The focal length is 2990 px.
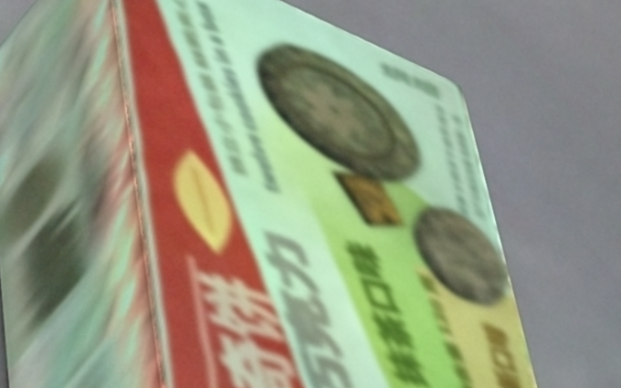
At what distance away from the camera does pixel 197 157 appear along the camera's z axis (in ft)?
1.96

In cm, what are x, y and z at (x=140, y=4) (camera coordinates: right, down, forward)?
(-3.6, -4.0, 62.3)

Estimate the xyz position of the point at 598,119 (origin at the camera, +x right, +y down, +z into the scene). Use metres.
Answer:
(0.079, -0.020, 0.819)

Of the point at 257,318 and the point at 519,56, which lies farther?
the point at 519,56

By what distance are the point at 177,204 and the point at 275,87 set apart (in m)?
0.06

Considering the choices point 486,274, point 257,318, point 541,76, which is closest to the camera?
point 257,318

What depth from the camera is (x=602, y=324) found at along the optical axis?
29.46 inches

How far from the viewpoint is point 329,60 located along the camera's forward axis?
0.65 metres

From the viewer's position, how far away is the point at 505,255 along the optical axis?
2.438ft

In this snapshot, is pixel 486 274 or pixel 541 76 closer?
pixel 486 274

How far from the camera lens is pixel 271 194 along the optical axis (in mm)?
605

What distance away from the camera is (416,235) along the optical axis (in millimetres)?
628

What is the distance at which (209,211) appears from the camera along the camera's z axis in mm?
588

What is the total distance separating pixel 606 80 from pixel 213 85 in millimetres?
241

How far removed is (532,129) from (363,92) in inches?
5.83

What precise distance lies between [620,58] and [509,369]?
0.25m

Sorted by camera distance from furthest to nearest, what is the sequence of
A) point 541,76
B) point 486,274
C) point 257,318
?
point 541,76, point 486,274, point 257,318

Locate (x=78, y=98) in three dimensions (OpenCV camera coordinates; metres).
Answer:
(-0.048, -0.020, 0.614)

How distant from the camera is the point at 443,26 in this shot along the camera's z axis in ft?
2.63

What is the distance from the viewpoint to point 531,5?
84.0 cm

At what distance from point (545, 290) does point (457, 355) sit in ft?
0.46

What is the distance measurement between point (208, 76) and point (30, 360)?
7.3 centimetres
